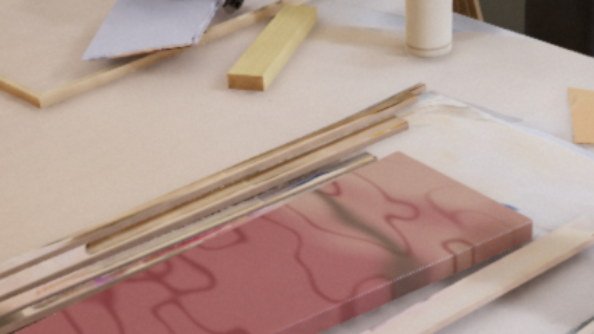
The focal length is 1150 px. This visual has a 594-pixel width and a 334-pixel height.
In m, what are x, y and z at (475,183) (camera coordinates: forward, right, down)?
(1.092, 0.170, 0.016)

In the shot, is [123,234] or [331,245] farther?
[123,234]

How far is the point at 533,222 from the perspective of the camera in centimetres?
102.0

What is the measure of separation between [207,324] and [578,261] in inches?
12.73

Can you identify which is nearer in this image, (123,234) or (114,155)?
(123,234)

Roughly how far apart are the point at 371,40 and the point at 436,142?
0.345 meters

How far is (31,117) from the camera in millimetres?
1337

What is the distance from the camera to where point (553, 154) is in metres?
1.152

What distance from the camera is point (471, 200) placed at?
3.363 feet

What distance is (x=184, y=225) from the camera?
1062 mm

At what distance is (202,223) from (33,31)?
2.113 feet

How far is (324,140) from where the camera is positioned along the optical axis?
1213 mm

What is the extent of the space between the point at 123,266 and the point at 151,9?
0.609m

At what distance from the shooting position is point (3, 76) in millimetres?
1408

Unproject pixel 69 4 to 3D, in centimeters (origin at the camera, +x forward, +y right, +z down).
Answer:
(166.1, -32.6, -23.3)

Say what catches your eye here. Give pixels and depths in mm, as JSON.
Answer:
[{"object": "long thin strip", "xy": [578, 233], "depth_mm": 987}, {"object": "yellow block", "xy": [267, 43], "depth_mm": 1435}, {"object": "red panel", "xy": [335, 268], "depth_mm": 947}]

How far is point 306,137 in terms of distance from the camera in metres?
1.207
